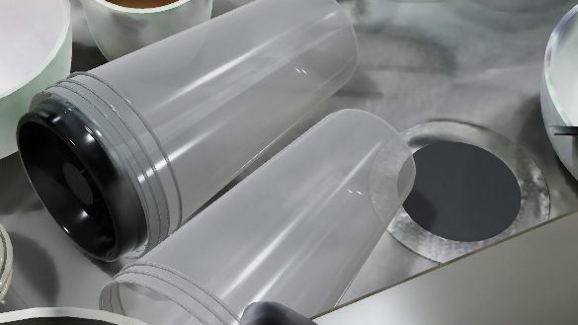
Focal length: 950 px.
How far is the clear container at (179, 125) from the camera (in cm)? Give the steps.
True size ≈ 8.8 cm
Edge pixels: (146, 46), (242, 171)
Size in the image = √((242 - 146)² + (171 - 46)²) = 158 px
Depth = focal length × true size / size in the image = 950 × 8.8 / 158 = 52.9 cm
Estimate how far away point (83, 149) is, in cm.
47.5
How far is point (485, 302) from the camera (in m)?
0.326
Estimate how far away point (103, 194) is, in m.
0.478
